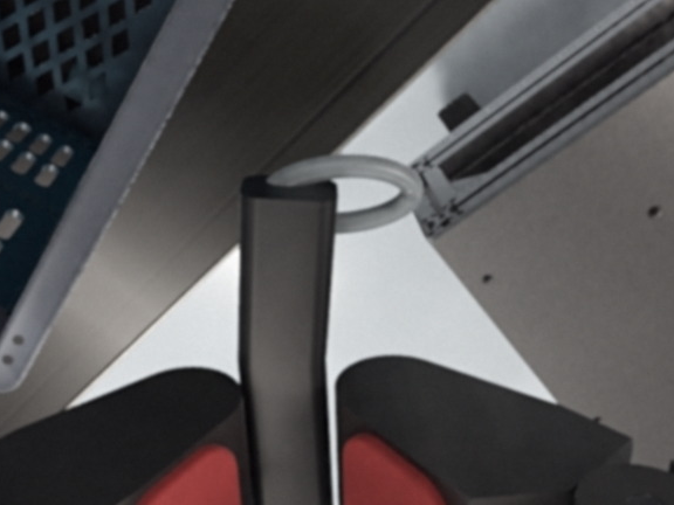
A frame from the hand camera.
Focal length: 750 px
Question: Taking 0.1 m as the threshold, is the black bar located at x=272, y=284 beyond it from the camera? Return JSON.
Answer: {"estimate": true}

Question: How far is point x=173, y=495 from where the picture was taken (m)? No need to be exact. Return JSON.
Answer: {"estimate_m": 0.13}

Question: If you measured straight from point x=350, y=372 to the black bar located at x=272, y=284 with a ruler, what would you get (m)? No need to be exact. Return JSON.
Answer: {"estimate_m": 0.03}

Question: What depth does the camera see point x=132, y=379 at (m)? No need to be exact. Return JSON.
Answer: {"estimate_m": 1.16}

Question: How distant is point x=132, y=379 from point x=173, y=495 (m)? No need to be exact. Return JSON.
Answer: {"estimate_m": 1.08}

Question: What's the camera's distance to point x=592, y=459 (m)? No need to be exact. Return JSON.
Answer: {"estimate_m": 0.13}

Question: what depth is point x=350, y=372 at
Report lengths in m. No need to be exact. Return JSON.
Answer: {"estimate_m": 0.16}

